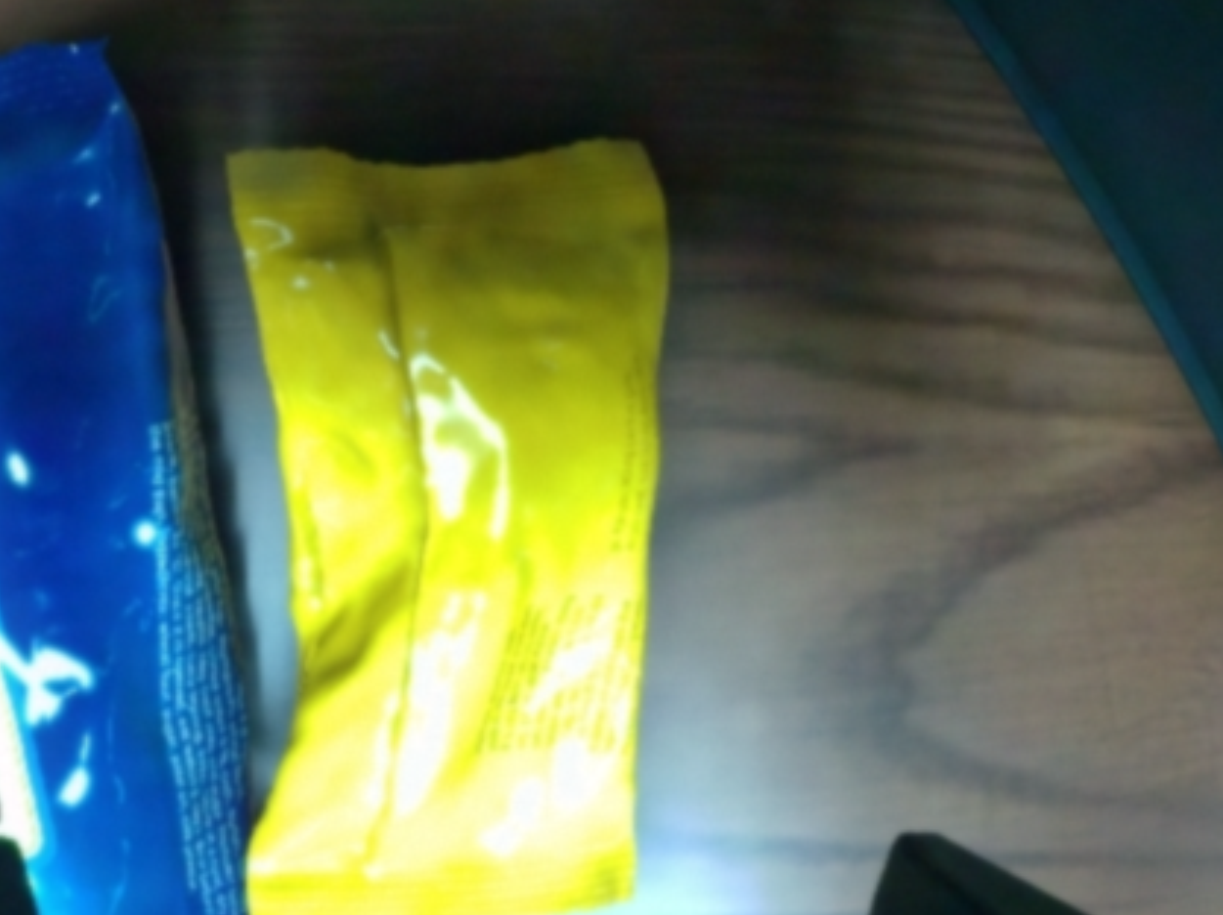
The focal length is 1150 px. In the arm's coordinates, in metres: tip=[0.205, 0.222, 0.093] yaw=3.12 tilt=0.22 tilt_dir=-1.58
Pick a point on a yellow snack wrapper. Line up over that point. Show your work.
Yellow snack wrapper: pixel (488, 488)
Going straight down, the gripper lands at: (459, 671)
Error right in the picture ~ 0.004 m
Error up in the picture ~ 0.025 m
Picture right, in the arm's axes = (cos(yaw), sin(yaw)) = (cos(3.12), sin(3.12)) = (-1.000, 0.022)
Picture up, in the arm's axes = (-sin(yaw), cos(yaw)) = (-0.022, -1.000)
Move = error right * picture right + error up * picture up = 0.004 * (-1.000, 0.022) + 0.025 * (-0.022, -1.000) = (-0.005, -0.025) m
New position = tip + move = (0.205, 0.222) + (-0.005, -0.025) = (0.200, 0.197) m
Length of the move = sqrt((-0.005)**2 + (-0.025)**2) = 0.025 m
Lined up before the move (within 0.02 m)? 0.025 >= 0.02, so no
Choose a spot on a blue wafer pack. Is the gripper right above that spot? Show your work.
Blue wafer pack: pixel (51, 725)
Going straight down, the gripper lands at: (459, 671)
Error right in the picture ~ -0.056 m
Error up in the picture ~ -0.007 m
Picture right, in the arm's axes = (cos(yaw), sin(yaw)) = (cos(3.12), sin(3.12)) = (-1.000, 0.022)
Picture up, in the arm's axes = (-sin(yaw), cos(yaw)) = (-0.022, -1.000)
Move = error right * picture right + error up * picture up = -0.056 * (-1.000, 0.022) + (-0.007) * (-0.022, -1.000) = (0.056, 0.006) m
New position = tip + move = (0.205, 0.222) + (0.056, 0.006) = (0.261, 0.228) m
Length of the move = sqrt(0.056**2 + 0.006**2) = 0.056 m
Lined up (within 0.02 m)? 0.056 >= 0.02, so no
